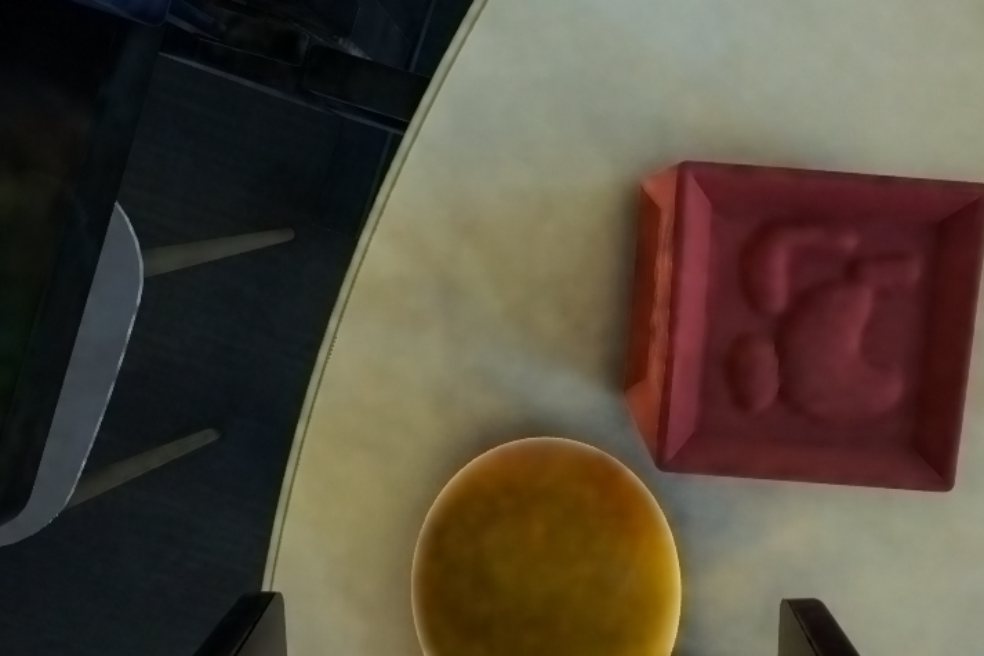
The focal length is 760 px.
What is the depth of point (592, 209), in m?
0.183
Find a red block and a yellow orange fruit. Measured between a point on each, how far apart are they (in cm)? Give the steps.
Red block: pixel (827, 281), depth ~ 13.3 cm
Yellow orange fruit: pixel (493, 565), depth ~ 13.9 cm
Offset across the image ~ 7.9 cm
Depth offset = 13.9 - 13.3 = 0.6 cm
Straight-line distance = sqrt(offset across the image**2 + depth offset**2) = sqrt(7.9**2 + 0.6**2) = 7.9 cm
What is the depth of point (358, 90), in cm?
26.5
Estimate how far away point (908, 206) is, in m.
0.129
